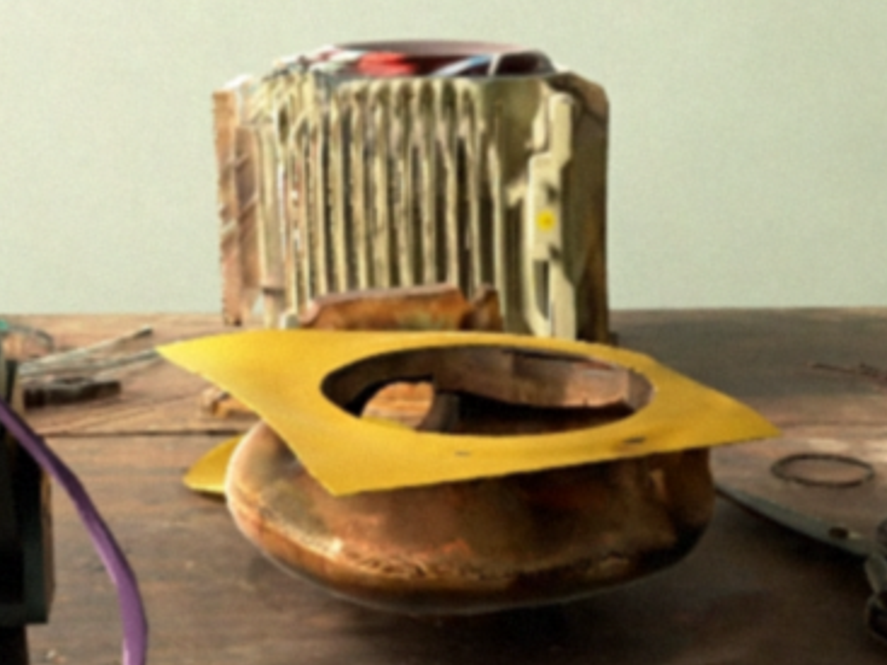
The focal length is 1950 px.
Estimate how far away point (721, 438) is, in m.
0.860
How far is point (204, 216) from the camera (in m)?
2.223
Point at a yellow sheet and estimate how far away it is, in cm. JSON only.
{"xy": [247, 363], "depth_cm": 93.6}
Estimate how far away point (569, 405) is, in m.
0.999
